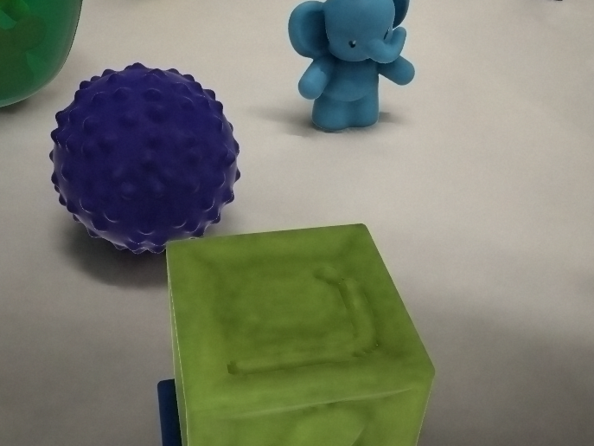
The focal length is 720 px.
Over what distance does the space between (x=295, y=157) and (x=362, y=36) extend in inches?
3.07

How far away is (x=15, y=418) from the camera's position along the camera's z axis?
0.265 meters

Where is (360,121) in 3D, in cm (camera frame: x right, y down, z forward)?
(3.9, -6.3, 44.6)

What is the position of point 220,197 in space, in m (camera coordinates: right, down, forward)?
(-0.034, -0.011, 0.318)

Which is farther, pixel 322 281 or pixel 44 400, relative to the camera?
pixel 44 400

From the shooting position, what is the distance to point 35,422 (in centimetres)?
26.4

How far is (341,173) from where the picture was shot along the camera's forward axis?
0.408 meters

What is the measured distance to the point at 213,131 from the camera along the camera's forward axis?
1.011ft

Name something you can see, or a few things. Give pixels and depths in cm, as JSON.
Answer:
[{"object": "light green block", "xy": [332, 379], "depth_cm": 15.0}, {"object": "purple ball", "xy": [142, 191], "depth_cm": 29.3}]

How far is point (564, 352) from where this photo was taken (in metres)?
0.308

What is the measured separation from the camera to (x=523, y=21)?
2.020ft

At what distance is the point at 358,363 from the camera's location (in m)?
0.155

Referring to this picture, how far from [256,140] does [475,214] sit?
5.39 inches

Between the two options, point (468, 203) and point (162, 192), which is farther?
point (468, 203)

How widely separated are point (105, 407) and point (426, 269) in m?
0.161

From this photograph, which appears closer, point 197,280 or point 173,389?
point 197,280

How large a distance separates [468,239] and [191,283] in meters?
0.226

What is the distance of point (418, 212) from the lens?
38.3 centimetres
